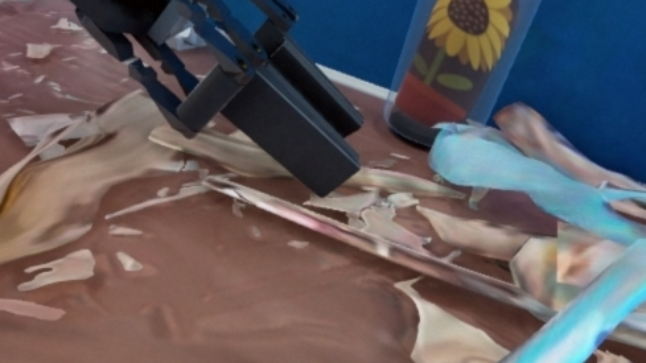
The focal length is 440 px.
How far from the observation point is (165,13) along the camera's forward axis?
0.155 metres

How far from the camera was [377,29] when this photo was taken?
0.327 m

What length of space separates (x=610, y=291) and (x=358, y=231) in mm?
81

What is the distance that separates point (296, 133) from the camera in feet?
0.560

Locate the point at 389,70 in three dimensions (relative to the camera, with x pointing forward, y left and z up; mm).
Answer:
(333, -48, 83)

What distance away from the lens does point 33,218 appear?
143 millimetres

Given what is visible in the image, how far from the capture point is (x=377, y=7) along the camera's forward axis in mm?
321

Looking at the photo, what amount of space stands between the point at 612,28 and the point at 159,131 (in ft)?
0.848

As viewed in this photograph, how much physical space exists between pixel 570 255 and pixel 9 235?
0.578ft

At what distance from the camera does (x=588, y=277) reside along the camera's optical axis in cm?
13.1

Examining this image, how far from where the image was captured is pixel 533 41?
0.282 metres

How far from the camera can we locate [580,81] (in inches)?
10.91

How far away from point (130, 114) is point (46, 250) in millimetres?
93

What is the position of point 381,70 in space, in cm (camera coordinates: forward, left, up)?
(33.6, -4.3, 8.4)
